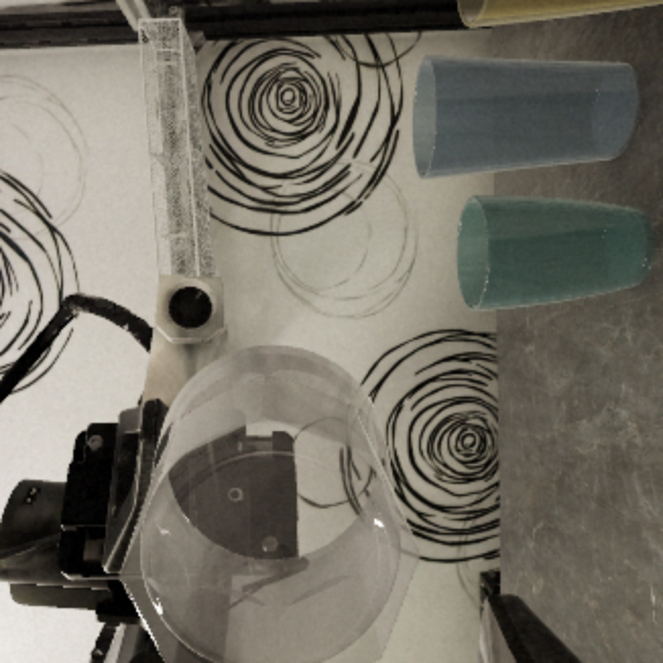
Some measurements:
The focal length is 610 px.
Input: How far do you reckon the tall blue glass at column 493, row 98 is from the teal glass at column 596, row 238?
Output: 4.5 inches
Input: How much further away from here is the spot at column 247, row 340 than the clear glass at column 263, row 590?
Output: 26.3 inches
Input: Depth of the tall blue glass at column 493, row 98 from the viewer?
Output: 16.2 inches
